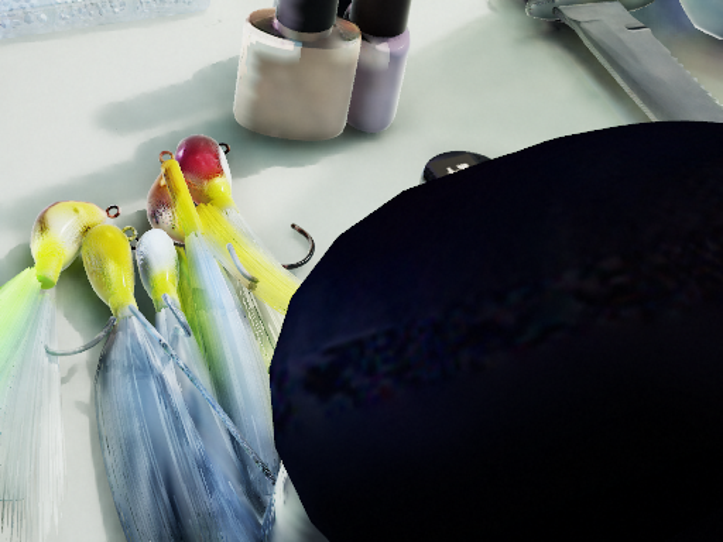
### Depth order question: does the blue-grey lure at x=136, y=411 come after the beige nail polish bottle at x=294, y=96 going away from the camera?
no

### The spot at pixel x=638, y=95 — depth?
about 43.9cm

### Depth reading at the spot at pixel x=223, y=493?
about 30.2cm

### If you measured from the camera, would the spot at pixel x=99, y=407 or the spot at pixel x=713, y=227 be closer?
the spot at pixel x=713, y=227

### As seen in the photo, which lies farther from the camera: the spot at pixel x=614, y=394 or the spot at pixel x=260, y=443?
the spot at pixel x=260, y=443

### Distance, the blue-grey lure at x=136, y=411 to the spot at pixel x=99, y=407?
about 0.9cm

